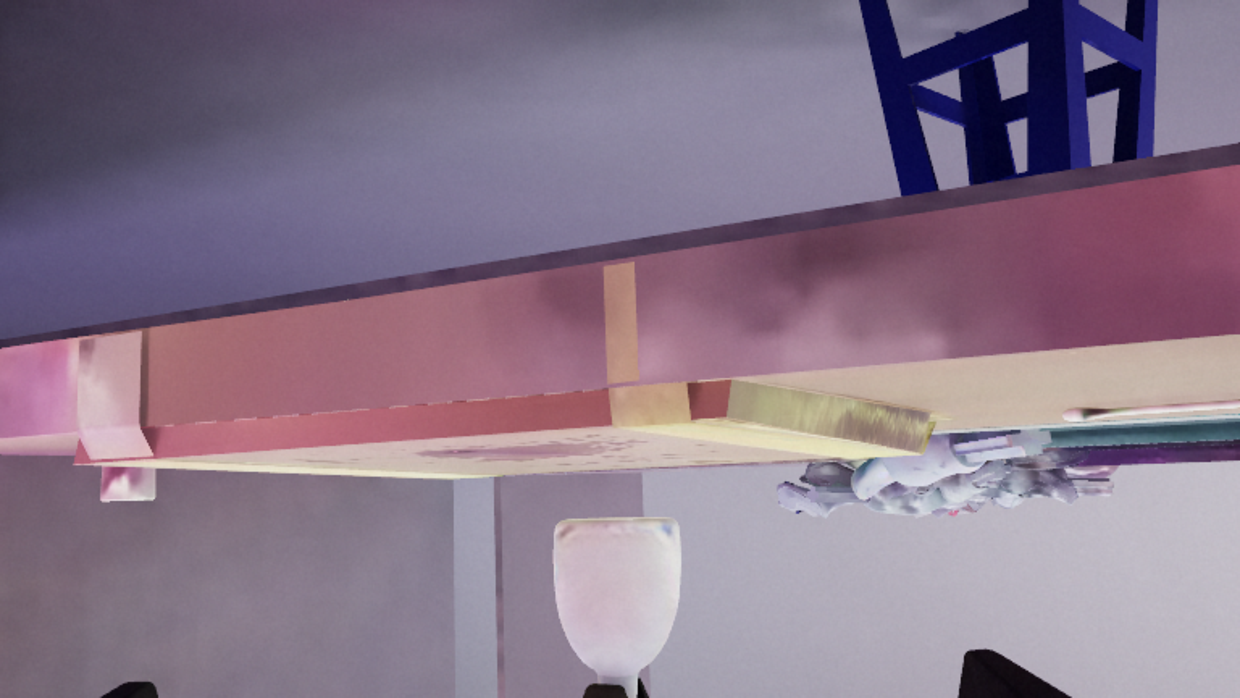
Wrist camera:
**Question:** check: width of the white bottle at x=633, y=571 < 2.1 cm? Write 1 for yes and 0 for no.
**Answer:** 0

**Question:** Estimate the real-world distance between the cotton swab at x=1090, y=414 and the white bottle at x=633, y=571. Use centimeters.
**Answer:** They're about 16.6 cm apart.

